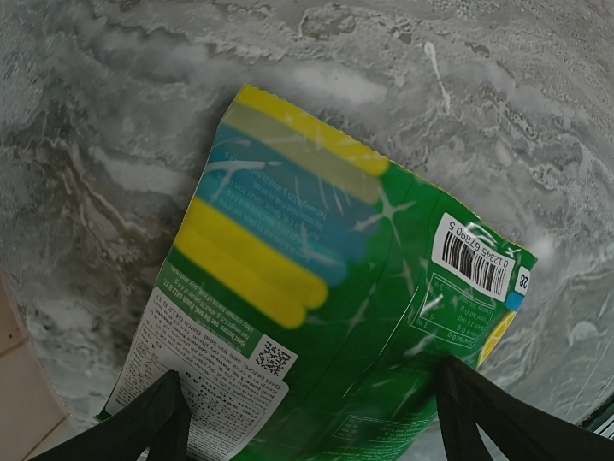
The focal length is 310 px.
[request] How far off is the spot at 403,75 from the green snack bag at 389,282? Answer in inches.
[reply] Somewhere around 2.9 inches.
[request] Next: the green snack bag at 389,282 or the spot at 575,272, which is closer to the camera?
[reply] The green snack bag at 389,282 is in front.
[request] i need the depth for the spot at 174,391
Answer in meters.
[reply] Depth: 0.084 meters.
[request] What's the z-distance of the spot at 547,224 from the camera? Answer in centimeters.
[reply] Close to 10.7 centimeters.
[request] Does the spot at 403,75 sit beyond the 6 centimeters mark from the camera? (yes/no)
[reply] yes
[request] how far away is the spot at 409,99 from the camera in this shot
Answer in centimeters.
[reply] About 9.9 centimeters.
